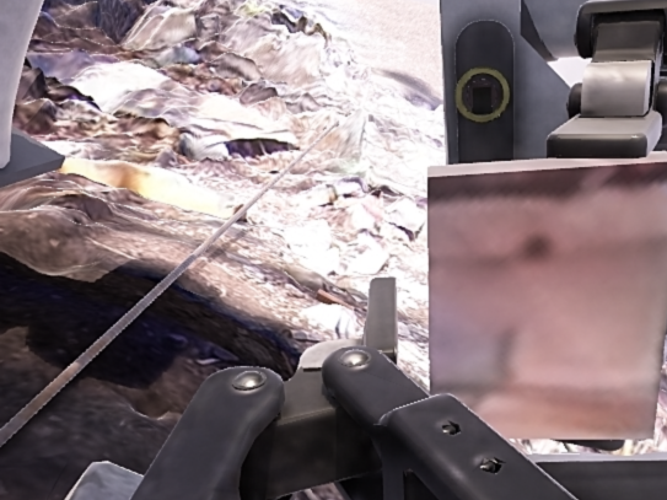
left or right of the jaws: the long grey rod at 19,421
Left
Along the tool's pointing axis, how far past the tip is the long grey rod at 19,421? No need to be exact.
21 centimeters
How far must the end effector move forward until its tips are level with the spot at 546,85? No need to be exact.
16 centimeters
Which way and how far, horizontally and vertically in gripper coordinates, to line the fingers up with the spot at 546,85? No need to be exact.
3 centimeters right; 3 centimeters up
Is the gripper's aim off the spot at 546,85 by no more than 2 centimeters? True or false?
False
